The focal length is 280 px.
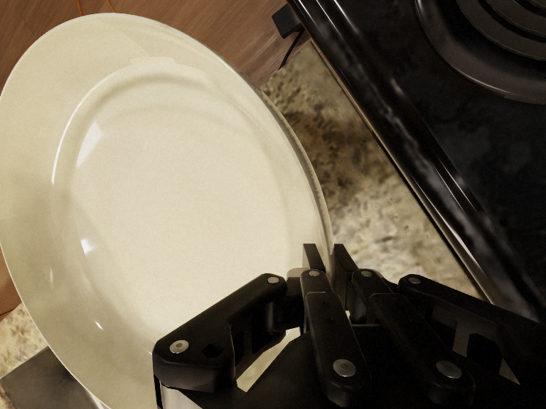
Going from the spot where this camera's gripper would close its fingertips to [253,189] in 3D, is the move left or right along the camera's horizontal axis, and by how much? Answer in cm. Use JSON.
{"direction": "left", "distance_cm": 4.3}

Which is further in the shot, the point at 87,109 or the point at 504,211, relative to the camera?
the point at 87,109

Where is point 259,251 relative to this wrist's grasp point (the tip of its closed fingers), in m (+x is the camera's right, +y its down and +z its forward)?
(-0.039, 0.000, 0.029)

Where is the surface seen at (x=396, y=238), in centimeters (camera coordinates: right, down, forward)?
(11.7, 3.3, 26.9)

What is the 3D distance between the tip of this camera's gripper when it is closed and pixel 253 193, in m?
0.063

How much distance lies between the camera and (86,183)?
257 millimetres

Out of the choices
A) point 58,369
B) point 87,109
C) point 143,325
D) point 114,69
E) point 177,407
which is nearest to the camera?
point 177,407

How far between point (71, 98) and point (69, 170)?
0.227 ft

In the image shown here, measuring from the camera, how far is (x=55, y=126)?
0.238 metres

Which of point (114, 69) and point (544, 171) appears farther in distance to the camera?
point (114, 69)

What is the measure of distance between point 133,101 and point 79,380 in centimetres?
23.7

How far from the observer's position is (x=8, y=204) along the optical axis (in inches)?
9.63

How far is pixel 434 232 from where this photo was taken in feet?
0.842

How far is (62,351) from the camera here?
0.252m

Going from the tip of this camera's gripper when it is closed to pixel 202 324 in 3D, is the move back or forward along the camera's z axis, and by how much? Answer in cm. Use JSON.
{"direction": "back", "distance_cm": 8.1}

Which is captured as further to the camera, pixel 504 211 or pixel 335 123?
pixel 335 123

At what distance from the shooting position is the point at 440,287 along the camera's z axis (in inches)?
4.52

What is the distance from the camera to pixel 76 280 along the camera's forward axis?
281mm

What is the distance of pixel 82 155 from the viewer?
0.824 feet

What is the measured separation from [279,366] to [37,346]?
2.168 ft

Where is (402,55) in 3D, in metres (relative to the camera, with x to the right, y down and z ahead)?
(0.085, -0.097, 0.186)

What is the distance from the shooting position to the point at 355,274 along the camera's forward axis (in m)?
0.126

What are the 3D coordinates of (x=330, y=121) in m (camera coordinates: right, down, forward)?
(0.054, -0.079, 0.268)

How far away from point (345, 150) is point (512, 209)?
132 millimetres

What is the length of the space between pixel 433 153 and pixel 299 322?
14.4cm

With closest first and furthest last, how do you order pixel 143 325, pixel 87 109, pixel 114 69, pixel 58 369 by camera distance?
1. pixel 114 69
2. pixel 87 109
3. pixel 143 325
4. pixel 58 369

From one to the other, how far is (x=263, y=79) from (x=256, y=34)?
16.6 centimetres
